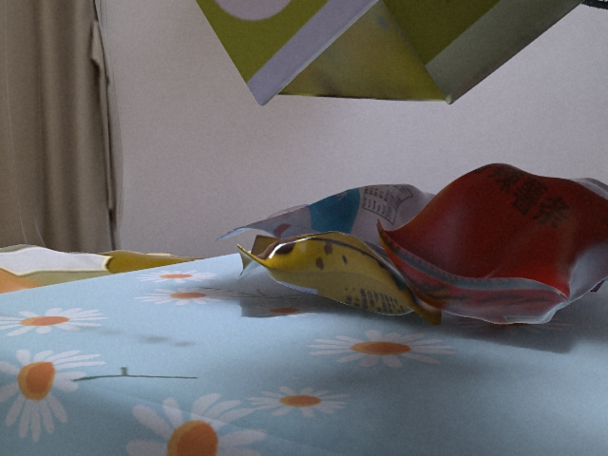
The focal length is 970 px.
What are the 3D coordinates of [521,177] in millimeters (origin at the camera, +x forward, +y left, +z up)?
(488, -109, 26)

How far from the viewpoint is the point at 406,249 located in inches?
19.19

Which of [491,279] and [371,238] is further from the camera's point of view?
[371,238]

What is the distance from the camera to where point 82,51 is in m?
1.99

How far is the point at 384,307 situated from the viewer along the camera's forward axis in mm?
502

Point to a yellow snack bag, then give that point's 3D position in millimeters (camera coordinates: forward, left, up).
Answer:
[328, 256], at (517, -13, -15)

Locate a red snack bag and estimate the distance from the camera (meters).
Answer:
(485, 264), 0.471 meters

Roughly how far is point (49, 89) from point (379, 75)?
1525 millimetres

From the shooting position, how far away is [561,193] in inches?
19.25

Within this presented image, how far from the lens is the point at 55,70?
2051 mm

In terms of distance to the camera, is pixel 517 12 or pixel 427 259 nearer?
pixel 427 259

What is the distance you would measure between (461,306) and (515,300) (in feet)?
0.11

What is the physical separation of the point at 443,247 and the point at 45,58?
5.672 ft

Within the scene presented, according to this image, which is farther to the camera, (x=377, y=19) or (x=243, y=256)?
(x=377, y=19)

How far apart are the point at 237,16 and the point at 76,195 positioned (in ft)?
5.16

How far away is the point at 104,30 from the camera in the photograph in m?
2.07

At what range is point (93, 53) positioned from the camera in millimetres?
2001

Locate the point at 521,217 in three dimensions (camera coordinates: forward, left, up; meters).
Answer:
(0.483, -0.108, 0.005)

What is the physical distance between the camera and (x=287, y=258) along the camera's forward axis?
0.51 meters
